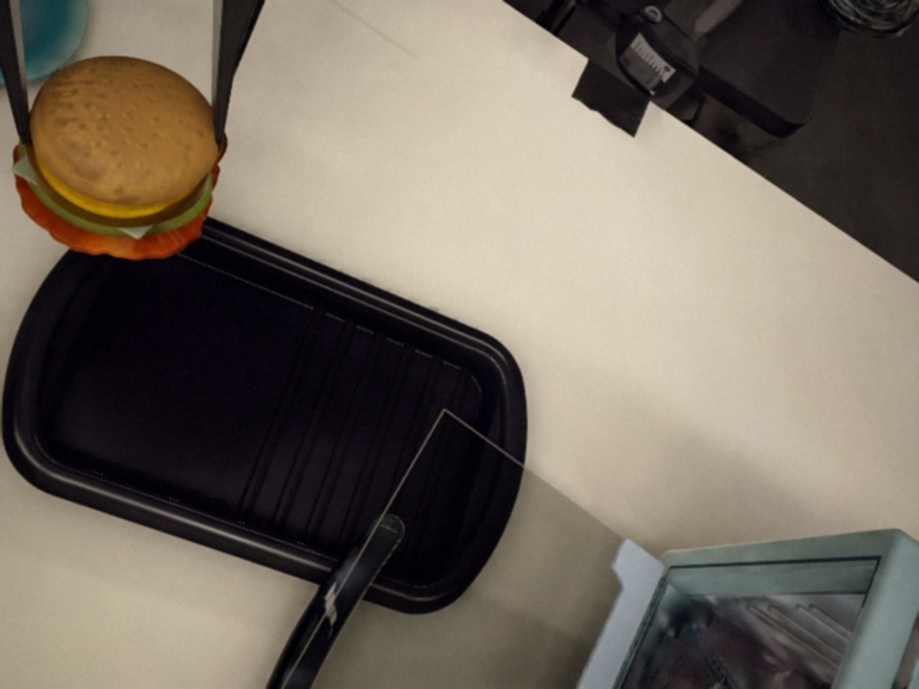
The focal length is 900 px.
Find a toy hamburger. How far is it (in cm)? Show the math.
Location: (128, 148)
Edges: (92, 254), (144, 59)
Size in pixels = sqrt((144 - 92)^2 + (254 - 59)^2) = 202 px
Real size: about 8.1 cm
Depth = focal length * real size / size in pixels = 900 * 8.1 / 202 = 36.1 cm
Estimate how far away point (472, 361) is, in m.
0.50
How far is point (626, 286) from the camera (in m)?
0.57
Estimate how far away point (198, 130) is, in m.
0.35
